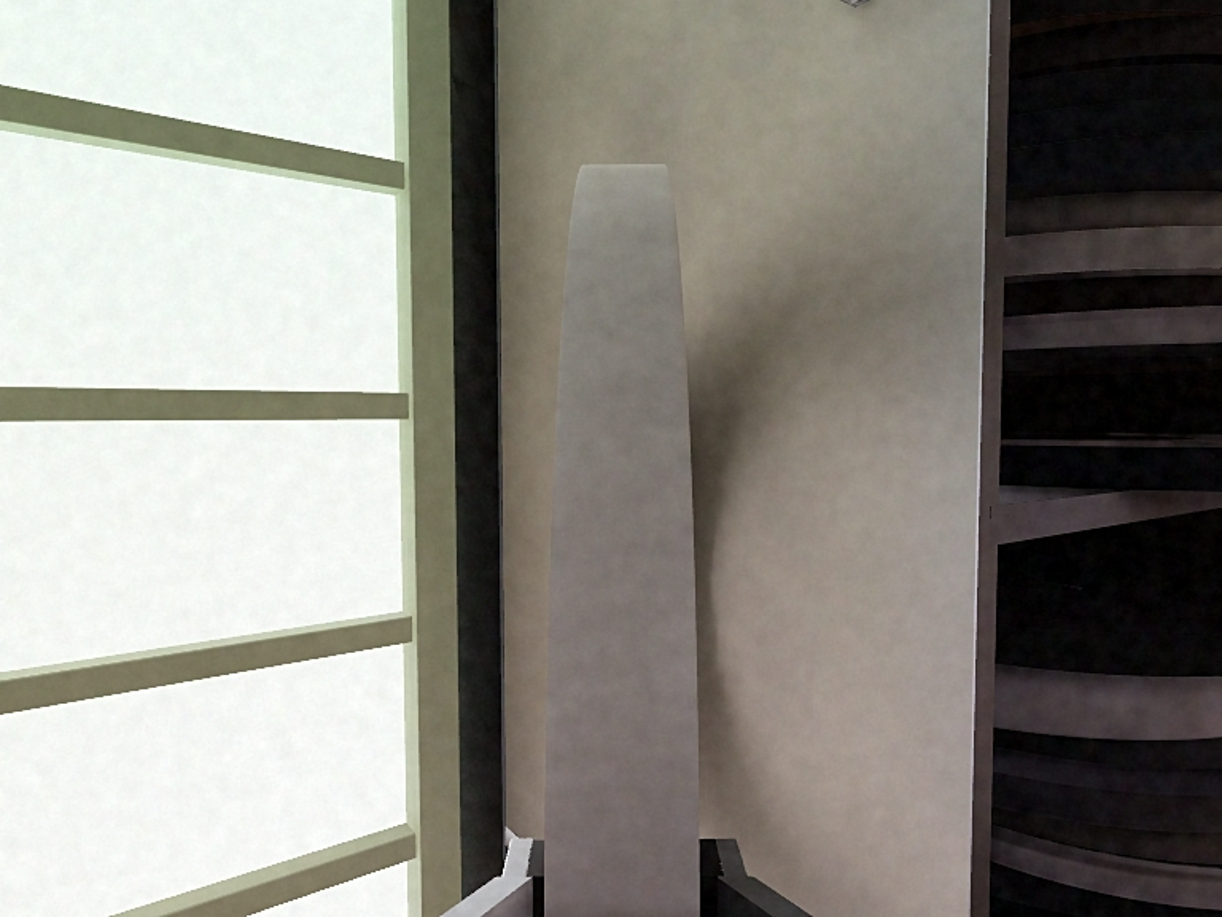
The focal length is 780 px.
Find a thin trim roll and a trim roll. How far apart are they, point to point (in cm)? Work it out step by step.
Thin trim roll: pixel (1054, 252), depth ≈ 45.2 cm
Trim roll: pixel (608, 588), depth ≈ 15.0 cm
Gap across the image ≈ 29.4 cm
Depth gap = 45.2 − 15.0 = 30.2 cm
Distance = √(gap across the image² + depth gap²) = √(29.4² + 30.2²) = 42.1 cm
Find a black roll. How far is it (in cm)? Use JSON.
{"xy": [1168, 155], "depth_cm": 41.2}
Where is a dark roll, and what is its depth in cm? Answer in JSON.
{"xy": [1050, 798], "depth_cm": 45.1}
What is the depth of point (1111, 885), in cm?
45.4
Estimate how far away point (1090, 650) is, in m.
0.448
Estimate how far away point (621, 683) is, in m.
0.146
